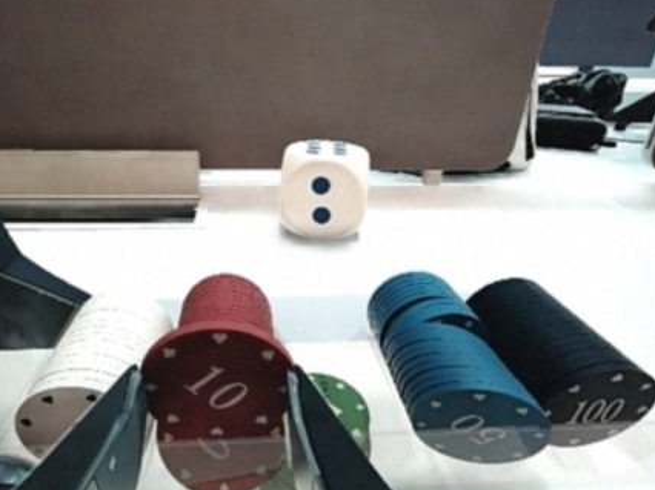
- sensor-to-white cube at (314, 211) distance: 15.8 inches.
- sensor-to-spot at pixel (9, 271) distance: 6.3 inches.
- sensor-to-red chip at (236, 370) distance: 3.9 inches.
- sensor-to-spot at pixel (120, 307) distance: 5.6 inches.
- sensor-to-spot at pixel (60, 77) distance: 17.8 inches.
